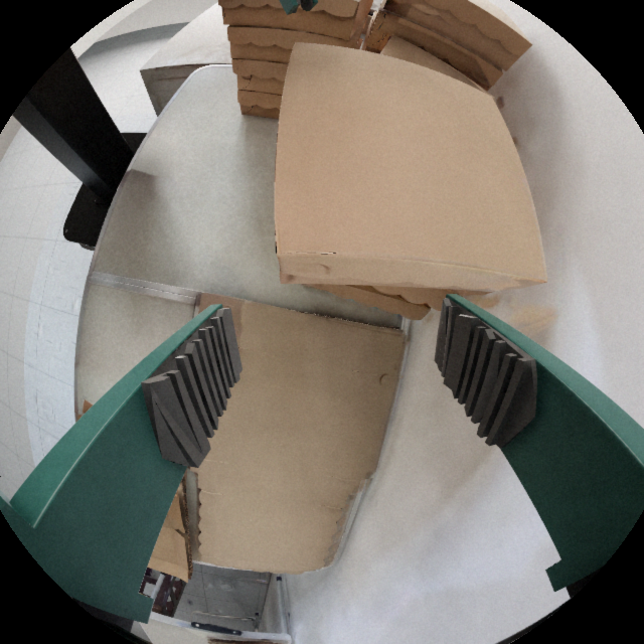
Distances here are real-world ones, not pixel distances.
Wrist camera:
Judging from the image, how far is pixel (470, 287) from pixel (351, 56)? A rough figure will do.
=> 21cm
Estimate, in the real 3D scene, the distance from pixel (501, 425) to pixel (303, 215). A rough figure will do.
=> 11cm
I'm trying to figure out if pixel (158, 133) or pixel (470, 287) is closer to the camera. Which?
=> pixel (470, 287)
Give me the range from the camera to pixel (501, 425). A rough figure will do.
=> 4cm
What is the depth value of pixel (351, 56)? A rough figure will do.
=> 13cm
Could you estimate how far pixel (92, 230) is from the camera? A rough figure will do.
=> 57cm
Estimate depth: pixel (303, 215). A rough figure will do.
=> 11cm
